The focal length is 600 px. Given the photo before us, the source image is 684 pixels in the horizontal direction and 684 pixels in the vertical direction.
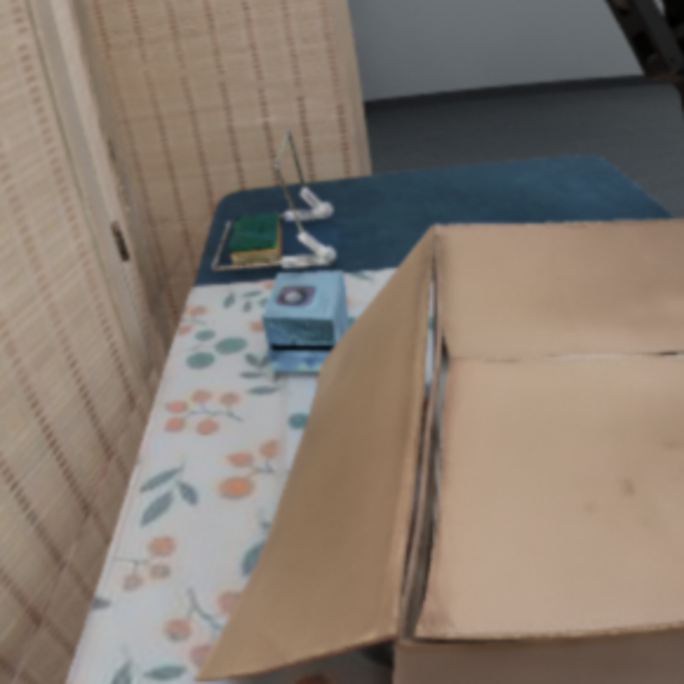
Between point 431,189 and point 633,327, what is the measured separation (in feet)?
2.171

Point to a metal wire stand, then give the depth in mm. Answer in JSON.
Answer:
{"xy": [306, 259], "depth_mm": 782}

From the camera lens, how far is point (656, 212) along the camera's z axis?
0.814 meters

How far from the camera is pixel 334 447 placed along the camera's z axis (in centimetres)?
38.5

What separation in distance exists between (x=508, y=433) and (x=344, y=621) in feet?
0.373

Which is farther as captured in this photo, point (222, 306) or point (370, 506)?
point (222, 306)

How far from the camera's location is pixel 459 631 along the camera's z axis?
202 millimetres

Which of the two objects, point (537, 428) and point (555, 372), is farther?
point (555, 372)

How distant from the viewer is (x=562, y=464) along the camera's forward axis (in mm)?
265

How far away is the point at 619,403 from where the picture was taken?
0.949ft

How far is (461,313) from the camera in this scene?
14.81 inches

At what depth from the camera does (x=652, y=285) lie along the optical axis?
374 mm

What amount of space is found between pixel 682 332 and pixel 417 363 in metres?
0.166

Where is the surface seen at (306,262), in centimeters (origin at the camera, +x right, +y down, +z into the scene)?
(-4.6, -10.5, 78.4)

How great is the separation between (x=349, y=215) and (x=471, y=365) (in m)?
0.624

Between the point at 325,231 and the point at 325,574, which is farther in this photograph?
the point at 325,231

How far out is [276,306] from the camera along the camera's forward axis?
59.0 centimetres

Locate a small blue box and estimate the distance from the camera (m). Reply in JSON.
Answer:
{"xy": [306, 330], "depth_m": 0.579}

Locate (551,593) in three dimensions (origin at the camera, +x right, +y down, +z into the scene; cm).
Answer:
(8.3, 9.7, 21.0)
